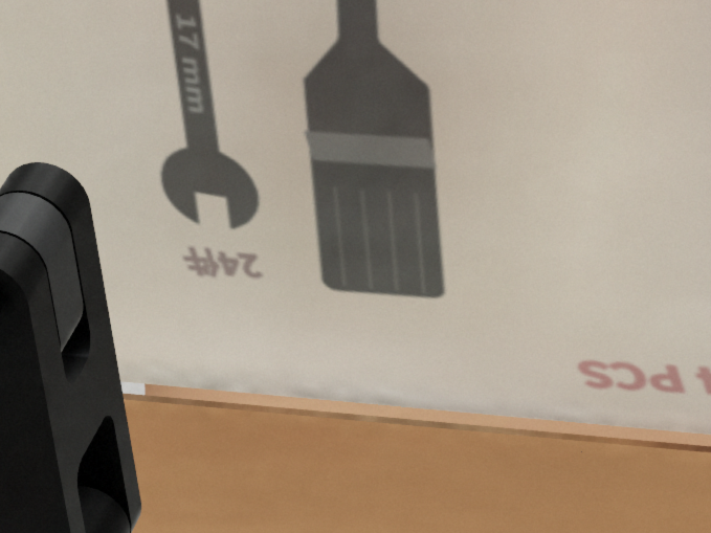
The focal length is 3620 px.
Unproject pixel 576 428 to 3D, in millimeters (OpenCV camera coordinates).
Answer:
(49, 36, 812)

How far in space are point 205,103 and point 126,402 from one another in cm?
8.4

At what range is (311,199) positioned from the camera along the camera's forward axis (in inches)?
27.86

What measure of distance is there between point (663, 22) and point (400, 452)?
4.95 inches

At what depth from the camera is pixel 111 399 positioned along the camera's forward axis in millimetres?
479

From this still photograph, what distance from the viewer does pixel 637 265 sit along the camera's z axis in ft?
2.300

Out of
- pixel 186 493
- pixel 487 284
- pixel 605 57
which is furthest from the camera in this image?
pixel 186 493

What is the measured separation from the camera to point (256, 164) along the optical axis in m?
0.705

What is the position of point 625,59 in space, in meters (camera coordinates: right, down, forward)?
(0.050, -0.038, 0.669)

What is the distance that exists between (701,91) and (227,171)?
0.097 meters

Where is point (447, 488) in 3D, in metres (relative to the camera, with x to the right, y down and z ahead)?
(0.019, 0.046, 0.747)

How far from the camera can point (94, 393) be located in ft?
1.551

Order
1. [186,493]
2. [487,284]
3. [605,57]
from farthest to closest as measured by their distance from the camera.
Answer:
[186,493] > [487,284] > [605,57]

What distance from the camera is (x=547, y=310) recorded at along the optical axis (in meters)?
0.714

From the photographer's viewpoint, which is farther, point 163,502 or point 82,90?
point 163,502

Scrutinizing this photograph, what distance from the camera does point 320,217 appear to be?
71.0 centimetres

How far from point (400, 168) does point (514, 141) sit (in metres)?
0.024

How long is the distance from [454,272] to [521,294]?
1.4 cm

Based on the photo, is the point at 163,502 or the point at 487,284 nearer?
the point at 487,284

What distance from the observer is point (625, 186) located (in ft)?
2.260

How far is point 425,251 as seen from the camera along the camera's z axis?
27.97 inches

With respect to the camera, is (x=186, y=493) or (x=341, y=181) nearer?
(x=341, y=181)

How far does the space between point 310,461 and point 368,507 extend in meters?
0.016
